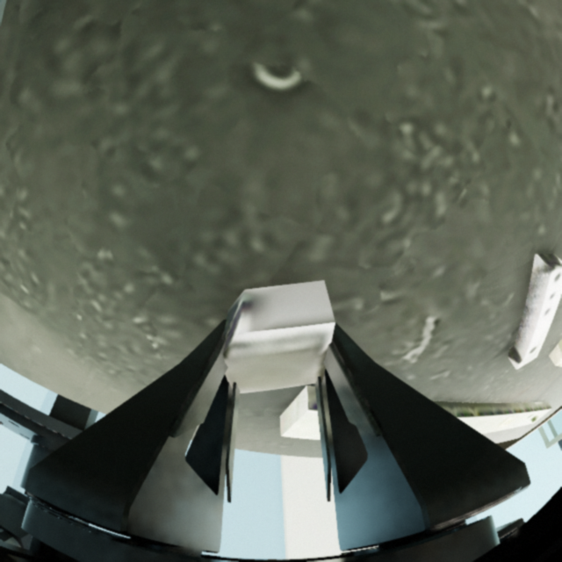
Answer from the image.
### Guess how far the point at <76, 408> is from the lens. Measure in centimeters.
21.1

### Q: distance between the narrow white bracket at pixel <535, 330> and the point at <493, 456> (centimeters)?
13.2

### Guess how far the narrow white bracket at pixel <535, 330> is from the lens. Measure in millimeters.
106

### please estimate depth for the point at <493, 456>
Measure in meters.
0.028

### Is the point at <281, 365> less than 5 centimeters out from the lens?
No

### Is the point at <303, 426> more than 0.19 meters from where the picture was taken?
No

